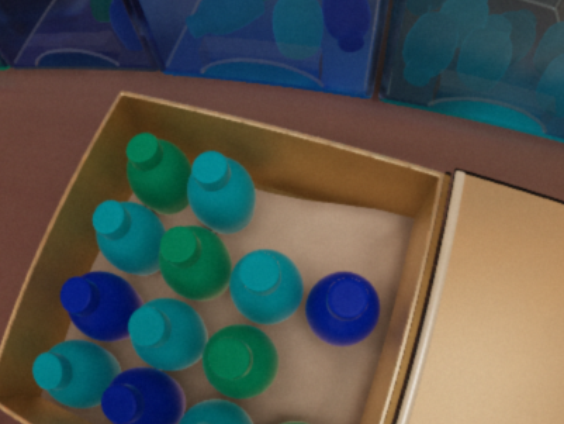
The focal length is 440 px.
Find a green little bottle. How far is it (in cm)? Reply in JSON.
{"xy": [203, 271], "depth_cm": 14.7}
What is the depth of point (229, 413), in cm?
13.3
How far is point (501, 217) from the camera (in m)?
0.133
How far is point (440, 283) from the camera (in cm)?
12.5
